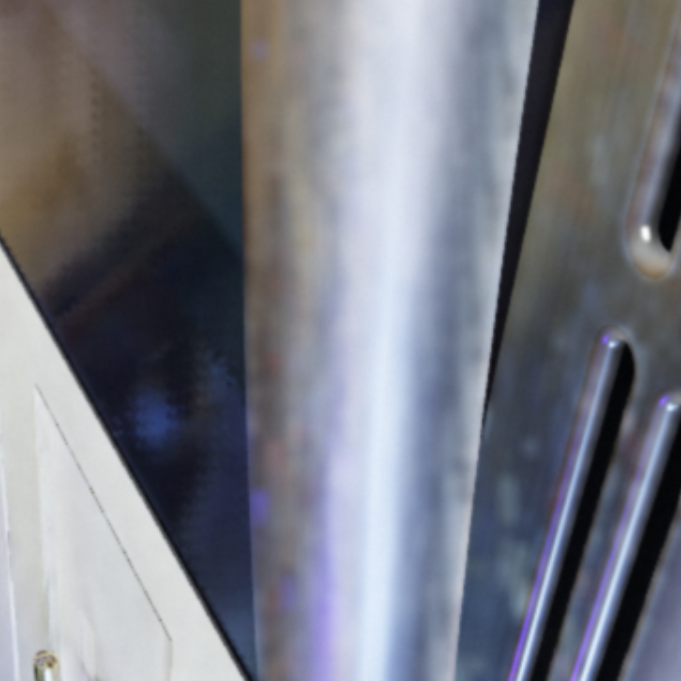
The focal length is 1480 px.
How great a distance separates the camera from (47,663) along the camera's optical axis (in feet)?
1.954

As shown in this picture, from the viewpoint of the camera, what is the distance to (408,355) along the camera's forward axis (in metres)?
0.153

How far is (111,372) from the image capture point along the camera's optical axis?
0.451 m

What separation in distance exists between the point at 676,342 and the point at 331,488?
5.3cm

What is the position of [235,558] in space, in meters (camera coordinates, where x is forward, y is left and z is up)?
(0.382, 0.027, -0.057)

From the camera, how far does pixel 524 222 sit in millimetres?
230

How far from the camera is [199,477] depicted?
0.395 m

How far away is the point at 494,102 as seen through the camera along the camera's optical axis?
13.9cm

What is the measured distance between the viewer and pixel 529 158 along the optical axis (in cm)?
22.5

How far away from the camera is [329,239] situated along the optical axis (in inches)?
5.80

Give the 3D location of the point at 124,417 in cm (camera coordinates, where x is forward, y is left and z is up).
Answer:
(44.8, 6.6, -2.3)

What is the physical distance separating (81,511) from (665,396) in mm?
437

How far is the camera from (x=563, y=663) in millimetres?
233

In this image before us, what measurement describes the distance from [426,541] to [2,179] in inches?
15.23

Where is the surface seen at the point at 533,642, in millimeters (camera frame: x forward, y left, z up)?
(245, -32, -50)
